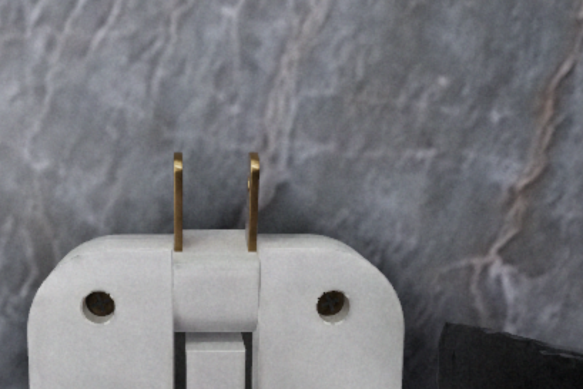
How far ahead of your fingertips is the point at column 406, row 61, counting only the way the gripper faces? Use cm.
3.5 cm.
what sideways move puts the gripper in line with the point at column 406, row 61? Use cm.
3.8 cm to the right.
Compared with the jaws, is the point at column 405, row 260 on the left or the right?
Right.
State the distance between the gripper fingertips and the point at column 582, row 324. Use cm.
7.7 cm.
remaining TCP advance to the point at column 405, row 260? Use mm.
16 mm.
